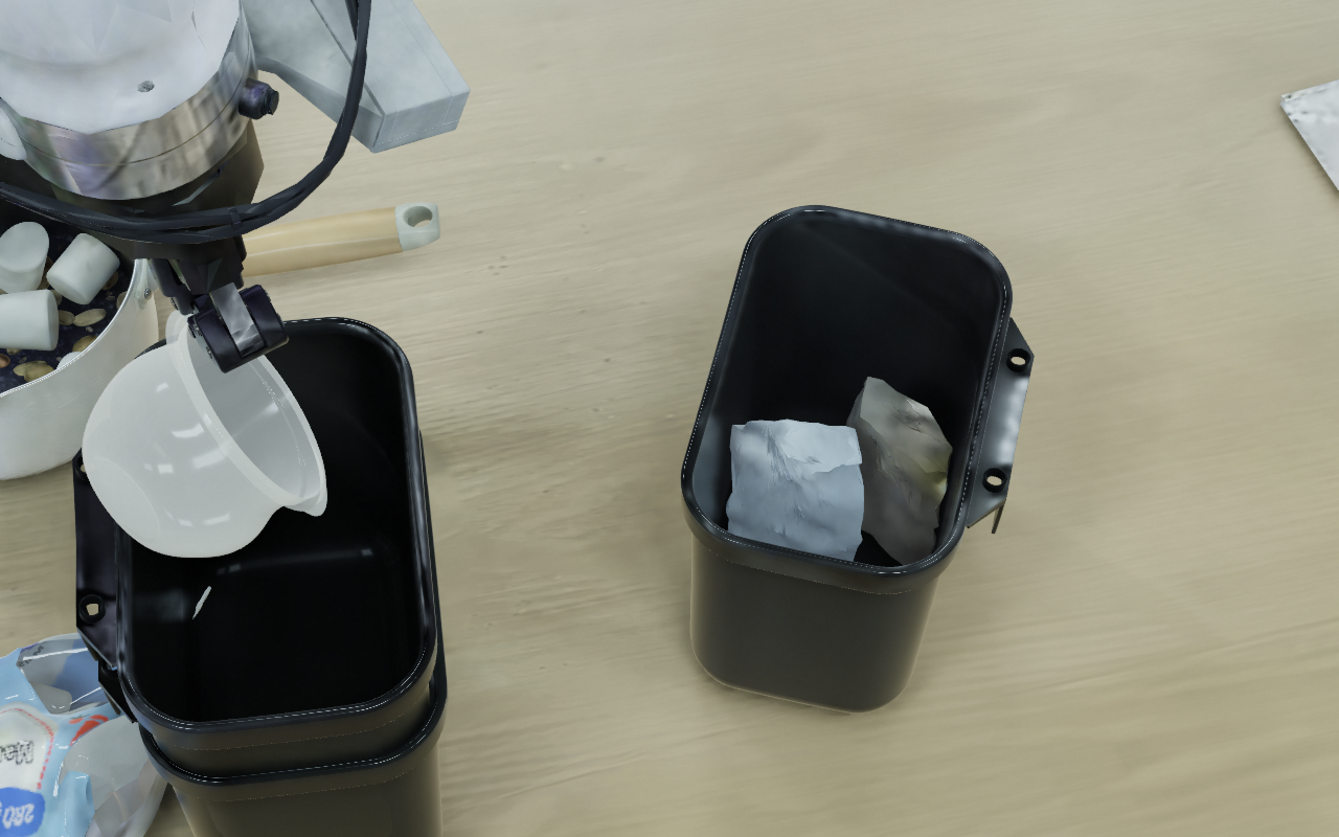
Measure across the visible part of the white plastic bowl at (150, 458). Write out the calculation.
Actual size ≈ 8.4 cm
Edge pixels: (148, 351), (245, 545)
Apparent size = sqrt((245 - 148)^2 + (545 - 351)^2) = 217 px
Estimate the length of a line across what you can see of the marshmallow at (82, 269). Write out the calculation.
Actual size ≈ 2.7 cm
Edge pixels: (63, 253), (103, 286)
Apparent size = sqrt((103 - 63)^2 + (286 - 253)^2) = 52 px
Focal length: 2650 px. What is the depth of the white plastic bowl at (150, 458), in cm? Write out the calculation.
Depth = focal length * actual size / apparent size = 2650 * 8.4 / 217 = 102.6 cm
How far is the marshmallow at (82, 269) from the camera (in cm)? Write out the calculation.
Depth = focal length * actual size / apparent size = 2650 * 2.7 / 52 = 137.6 cm
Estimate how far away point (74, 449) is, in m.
1.337
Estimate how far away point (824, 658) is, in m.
1.214
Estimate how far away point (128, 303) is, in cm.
130.8
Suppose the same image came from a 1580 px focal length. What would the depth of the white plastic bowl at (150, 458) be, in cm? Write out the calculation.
Depth = focal length * actual size / apparent size = 1580 * 8.4 / 217 = 61.2 cm
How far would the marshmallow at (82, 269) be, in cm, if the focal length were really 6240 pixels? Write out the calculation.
Depth = focal length * actual size / apparent size = 6240 * 2.7 / 52 = 324.0 cm
